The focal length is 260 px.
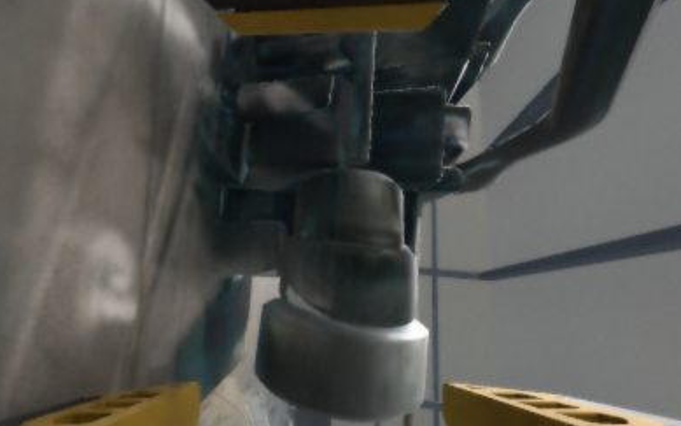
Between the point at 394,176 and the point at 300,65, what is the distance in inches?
2.48

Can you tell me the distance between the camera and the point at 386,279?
0.362ft

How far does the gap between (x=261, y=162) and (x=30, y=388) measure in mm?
97

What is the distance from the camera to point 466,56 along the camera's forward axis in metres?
0.126

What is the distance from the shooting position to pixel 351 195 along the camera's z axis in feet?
0.357

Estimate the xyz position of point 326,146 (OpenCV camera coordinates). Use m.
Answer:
(-0.008, -0.027, 0.113)

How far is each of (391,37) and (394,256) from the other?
0.095 meters

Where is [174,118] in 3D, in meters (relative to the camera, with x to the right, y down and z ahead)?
(-0.071, -0.039, 0.105)

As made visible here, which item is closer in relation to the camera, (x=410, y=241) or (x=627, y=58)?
(x=627, y=58)

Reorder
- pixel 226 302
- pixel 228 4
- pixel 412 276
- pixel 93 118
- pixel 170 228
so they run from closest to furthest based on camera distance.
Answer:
pixel 228 4 < pixel 93 118 < pixel 170 228 < pixel 412 276 < pixel 226 302

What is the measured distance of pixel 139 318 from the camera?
8.4 centimetres

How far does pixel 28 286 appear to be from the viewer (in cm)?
5.0

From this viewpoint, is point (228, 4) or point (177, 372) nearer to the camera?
point (228, 4)

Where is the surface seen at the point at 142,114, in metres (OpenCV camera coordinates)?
(-0.072, -0.035, 0.087)

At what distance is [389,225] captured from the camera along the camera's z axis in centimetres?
11.1

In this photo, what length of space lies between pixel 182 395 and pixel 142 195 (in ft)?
0.234

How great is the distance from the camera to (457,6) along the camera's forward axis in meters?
0.122

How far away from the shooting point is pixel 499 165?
0.132 meters

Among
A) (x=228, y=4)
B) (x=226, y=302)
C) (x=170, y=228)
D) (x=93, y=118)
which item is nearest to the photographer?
(x=228, y=4)

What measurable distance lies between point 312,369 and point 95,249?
0.086m

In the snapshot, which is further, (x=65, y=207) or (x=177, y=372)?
(x=177, y=372)

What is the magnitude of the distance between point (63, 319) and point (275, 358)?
7.5 cm

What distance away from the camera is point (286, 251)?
13.1cm
